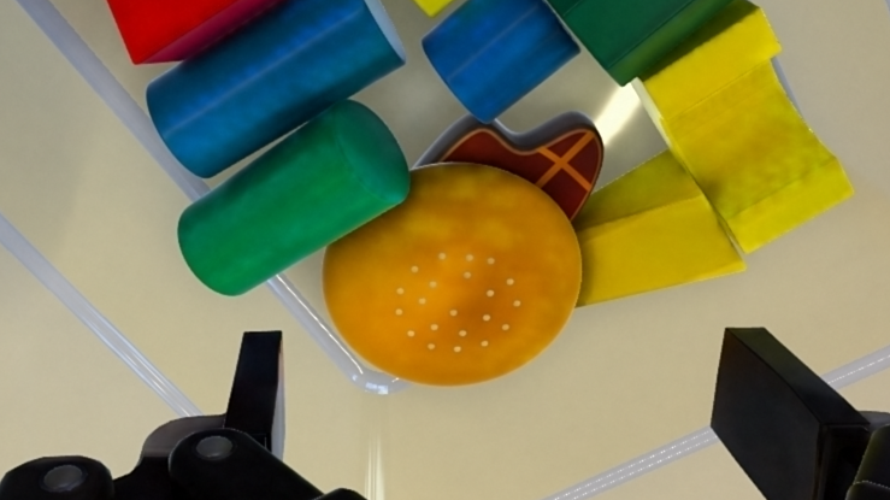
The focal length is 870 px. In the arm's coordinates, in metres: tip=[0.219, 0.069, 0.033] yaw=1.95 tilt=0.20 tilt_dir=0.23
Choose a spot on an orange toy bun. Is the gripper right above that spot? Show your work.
Orange toy bun: pixel (501, 304)
Going straight down, the gripper lands at: (458, 203)
Error right in the picture ≈ 0.014 m
Error up in the picture ≈ -0.027 m
Picture right, in the arm's axes = (cos(yaw), sin(yaw)) = (cos(1.95), sin(1.95)) = (-0.370, 0.929)
Picture up, in the arm's axes = (-sin(yaw), cos(yaw)) = (-0.929, -0.370)
Move = error right * picture right + error up * picture up = 0.014 * (-0.370, 0.929) + (-0.027) * (-0.929, -0.370) = (0.020, 0.023) m
New position = tip + move = (0.219, 0.069) + (0.020, 0.023) = (0.239, 0.092) m
Length of the move = sqrt(0.020^2 + 0.023^2) = 0.030 m
Lined up (within 0.02 m)? 0.030 >= 0.02, so no
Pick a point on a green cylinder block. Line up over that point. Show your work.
Green cylinder block: pixel (304, 193)
Going straight down, the gripper lands at: (458, 203)
Error right in the picture ≈ -0.039 m
Error up in the picture ≈ 0.008 m
Picture right, in the arm's axes = (cos(yaw), sin(yaw)) = (cos(1.95), sin(1.95)) = (-0.370, 0.929)
Picture up, in the arm's axes = (-sin(yaw), cos(yaw)) = (-0.929, -0.370)
Move = error right * picture right + error up * picture up = -0.039 * (-0.370, 0.929) + 0.008 * (-0.929, -0.370) = (0.007, -0.039) m
New position = tip + move = (0.219, 0.069) + (0.007, -0.039) = (0.226, 0.030) m
Length of the move = sqrt(0.007^2 + (-0.039)^2) = 0.040 m
Lined up before moving (within 0.02 m)? 0.040 >= 0.02, so no
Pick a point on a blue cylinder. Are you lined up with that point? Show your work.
Blue cylinder: pixel (189, 111)
Going straight down, the gripper lands at: (458, 203)
Error right in the picture ≈ -0.067 m
Error up in the picture ≈ 0.024 m
Picture right, in the arm's axes = (cos(yaw), sin(yaw)) = (cos(1.95), sin(1.95)) = (-0.370, 0.929)
Picture up, in the arm's axes = (-sin(yaw), cos(yaw)) = (-0.929, -0.370)
Move = error right * picture right + error up * picture up = -0.067 * (-0.370, 0.929) + 0.024 * (-0.929, -0.370) = (0.002, -0.071) m
New position = tip + move = (0.219, 0.069) + (0.002, -0.071) = (0.221, -0.002) m
Length of the move = sqrt(0.002^2 + (-0.071)^2) = 0.071 m
Lined up (within 0.02 m)? 0.071 >= 0.02, so no
